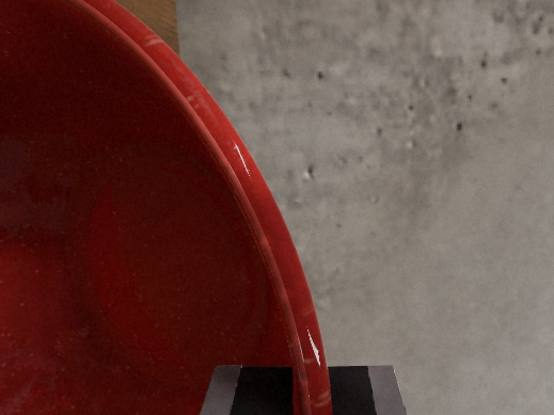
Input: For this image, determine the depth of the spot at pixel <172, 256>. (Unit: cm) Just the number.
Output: 15.5
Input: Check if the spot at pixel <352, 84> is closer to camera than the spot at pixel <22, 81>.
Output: no
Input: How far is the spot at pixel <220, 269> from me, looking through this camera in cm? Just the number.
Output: 14.6
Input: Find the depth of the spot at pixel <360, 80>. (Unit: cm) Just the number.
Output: 53.0
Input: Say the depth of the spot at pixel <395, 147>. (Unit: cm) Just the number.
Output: 53.8
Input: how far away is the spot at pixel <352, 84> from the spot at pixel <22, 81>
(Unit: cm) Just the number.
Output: 43.7
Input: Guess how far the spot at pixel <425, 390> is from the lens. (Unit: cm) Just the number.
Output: 59.0
